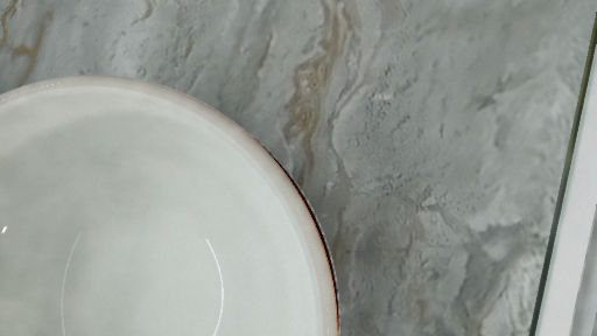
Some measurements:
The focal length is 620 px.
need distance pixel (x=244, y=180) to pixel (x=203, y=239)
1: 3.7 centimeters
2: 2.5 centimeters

1

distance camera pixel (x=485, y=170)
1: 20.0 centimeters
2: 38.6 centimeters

1

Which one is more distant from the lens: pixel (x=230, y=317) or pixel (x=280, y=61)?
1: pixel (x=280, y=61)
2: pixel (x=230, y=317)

1

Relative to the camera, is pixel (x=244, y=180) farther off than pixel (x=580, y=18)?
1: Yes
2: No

2

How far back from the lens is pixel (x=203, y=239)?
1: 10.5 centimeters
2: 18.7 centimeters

2

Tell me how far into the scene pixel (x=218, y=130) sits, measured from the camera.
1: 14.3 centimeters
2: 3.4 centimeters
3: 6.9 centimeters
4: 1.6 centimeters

1

